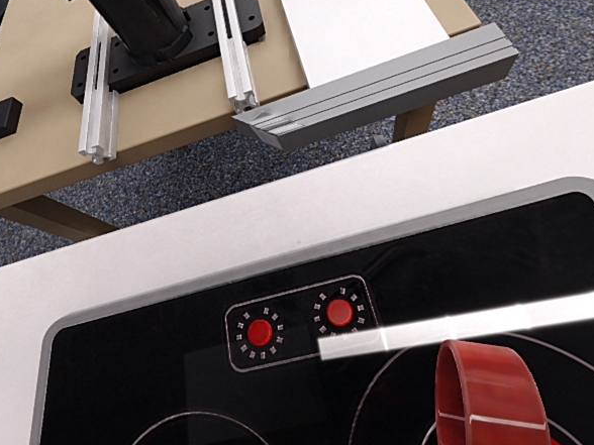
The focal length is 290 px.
I want to know how far point 47,214 is from the camera.
[a] 21.7 in [b] 13.9 in
=> b
Hey, which is nearer the camera, point 367,117 or point 414,317?
[a] point 367,117 [b] point 414,317
=> b
the depth at point 80,428?
[a] 5.3 in [b] 2.7 in [c] 10.2 in
=> a
How do point 347,117 and point 568,237 compare, which is closer to the camera?
[a] point 347,117 [b] point 568,237
=> b
What's the as-the-crow-flies distance from point 367,117 to point 568,237?
[a] 10.3 in [b] 5.2 in
=> b
What's the as-the-crow-flies distance from point 80,428 to point 421,63?
[a] 42.8 in [b] 84.4 in [c] 11.0 in [d] 21.7 in
=> c
I want to know how far point 421,63 is from the camera.
[a] 4.3 in [b] 7.7 in
=> b
